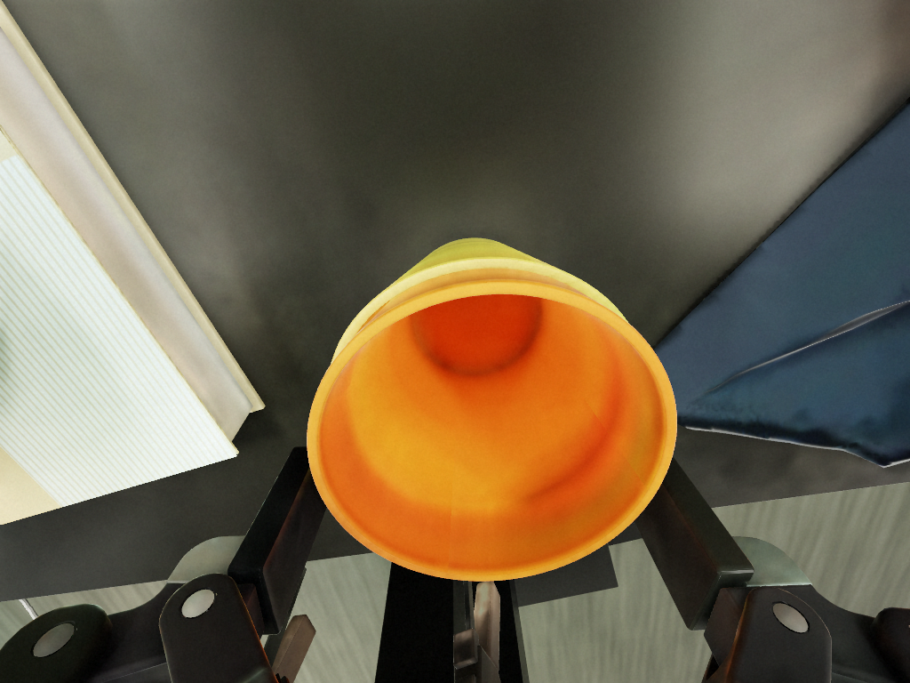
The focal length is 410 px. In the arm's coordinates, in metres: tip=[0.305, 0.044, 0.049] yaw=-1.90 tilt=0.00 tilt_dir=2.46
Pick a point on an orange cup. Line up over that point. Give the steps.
Orange cup: pixel (468, 440)
Spot straight below the gripper: (471, 371)
Gap right in the image ≈ -0.002 m
Gap up in the image ≈ -0.006 m
Image right, in the arm's axes = (cos(yaw), sin(yaw)) = (cos(-1.90), sin(-1.90)) = (-0.323, -0.946)
Image up, in the arm's axes = (-sin(yaw), cos(yaw)) = (0.946, -0.323)
Move = gap right × image right + gap up × image up = -0.002 × (-0.323, -0.946) + (-0.006) × (0.946, -0.323) = (-0.005, 0.004) m
New position = tip + move = (0.305, 0.044) + (-0.005, 0.004) = (0.300, 0.048) m
Distance to move = √((-0.005)² + 0.004²) = 0.006 m
Already lined up (within 0.02 m)? 0.006 < 0.02, so yes
